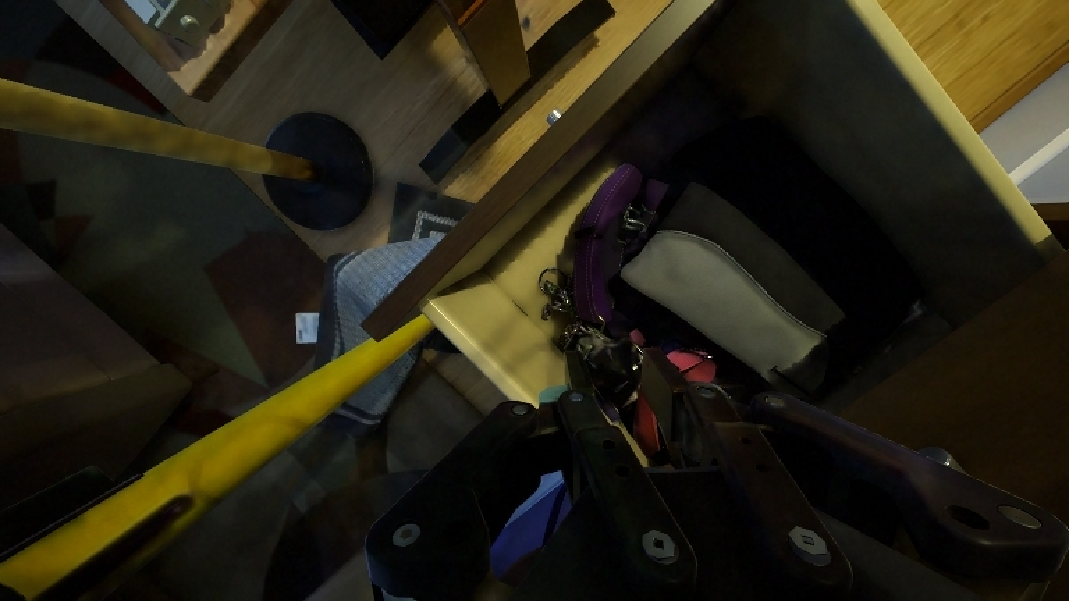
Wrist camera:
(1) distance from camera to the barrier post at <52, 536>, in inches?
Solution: 10.1 in
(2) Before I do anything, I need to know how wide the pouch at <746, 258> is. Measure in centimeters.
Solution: 16.0 cm
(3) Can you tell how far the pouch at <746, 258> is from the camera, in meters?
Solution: 0.314 m
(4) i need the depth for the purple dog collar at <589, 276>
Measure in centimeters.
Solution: 33.8 cm
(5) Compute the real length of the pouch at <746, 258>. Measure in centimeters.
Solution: 22.5 cm
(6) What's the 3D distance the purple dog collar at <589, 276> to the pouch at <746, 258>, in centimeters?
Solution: 13.0 cm
